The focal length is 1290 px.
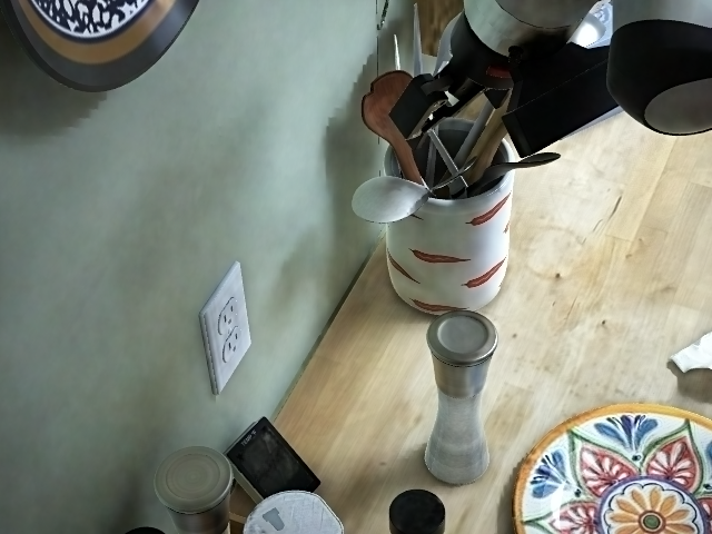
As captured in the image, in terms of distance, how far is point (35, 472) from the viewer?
0.917 metres

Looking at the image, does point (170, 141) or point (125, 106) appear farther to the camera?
point (170, 141)

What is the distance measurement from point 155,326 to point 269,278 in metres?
0.224

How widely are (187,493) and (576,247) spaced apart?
64.1cm

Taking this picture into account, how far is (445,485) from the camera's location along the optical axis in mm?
1283

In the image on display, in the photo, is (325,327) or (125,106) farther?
(325,327)

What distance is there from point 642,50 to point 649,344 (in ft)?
2.041

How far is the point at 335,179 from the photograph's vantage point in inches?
52.66

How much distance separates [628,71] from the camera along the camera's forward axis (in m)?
0.851

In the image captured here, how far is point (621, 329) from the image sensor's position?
4.653ft

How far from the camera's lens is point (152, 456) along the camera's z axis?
110.1 cm

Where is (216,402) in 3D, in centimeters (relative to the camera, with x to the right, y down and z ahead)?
(-13.0, 12.6, 120.1)

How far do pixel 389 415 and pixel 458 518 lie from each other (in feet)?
0.470

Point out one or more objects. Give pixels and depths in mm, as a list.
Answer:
- grinder [464, 451]: 1255 mm
- metal serving spoon [398, 200]: 1227 mm

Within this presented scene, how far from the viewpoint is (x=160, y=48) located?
84.7 cm

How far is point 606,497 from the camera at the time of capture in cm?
126.0

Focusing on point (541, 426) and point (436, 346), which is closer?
point (436, 346)

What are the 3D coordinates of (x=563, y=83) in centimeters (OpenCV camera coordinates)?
(15.5, -13.6, 96.1)
